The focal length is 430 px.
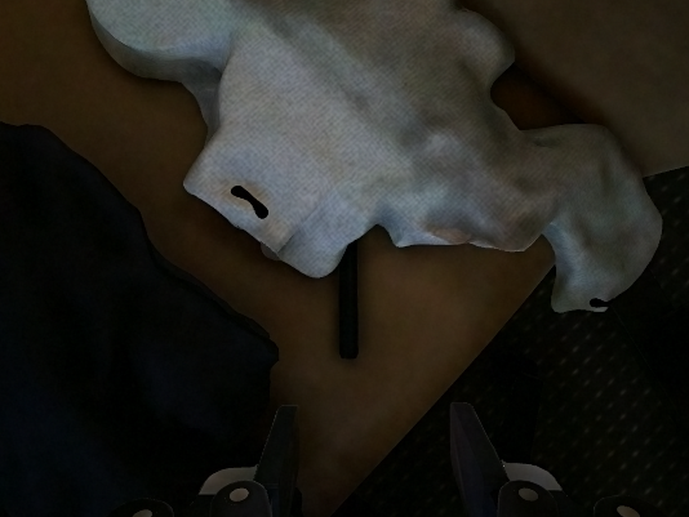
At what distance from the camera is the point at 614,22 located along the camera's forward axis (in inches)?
7.08

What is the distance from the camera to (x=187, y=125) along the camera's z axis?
257mm

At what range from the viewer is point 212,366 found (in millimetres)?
194

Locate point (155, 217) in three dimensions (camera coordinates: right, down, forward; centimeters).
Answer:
(-11.1, -2.5, 25.8)

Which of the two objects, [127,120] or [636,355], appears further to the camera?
[636,355]

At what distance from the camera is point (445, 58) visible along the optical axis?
22.1 centimetres

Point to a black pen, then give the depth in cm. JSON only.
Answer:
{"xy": [350, 350], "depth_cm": 23.9}

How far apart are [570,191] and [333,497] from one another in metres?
0.218

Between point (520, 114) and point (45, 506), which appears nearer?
point (45, 506)

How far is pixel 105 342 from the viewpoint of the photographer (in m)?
0.189

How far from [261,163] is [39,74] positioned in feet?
0.538

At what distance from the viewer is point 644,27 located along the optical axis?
0.563ft

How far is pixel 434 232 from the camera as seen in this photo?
0.218 meters

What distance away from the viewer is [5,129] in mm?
206

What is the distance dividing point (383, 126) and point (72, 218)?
0.151 m

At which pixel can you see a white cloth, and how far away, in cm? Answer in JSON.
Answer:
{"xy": [318, 159], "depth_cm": 21.5}

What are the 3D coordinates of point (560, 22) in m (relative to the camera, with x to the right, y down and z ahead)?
(0.105, -0.115, 0.202)

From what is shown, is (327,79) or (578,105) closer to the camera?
(327,79)

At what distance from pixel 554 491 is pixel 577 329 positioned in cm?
61.8
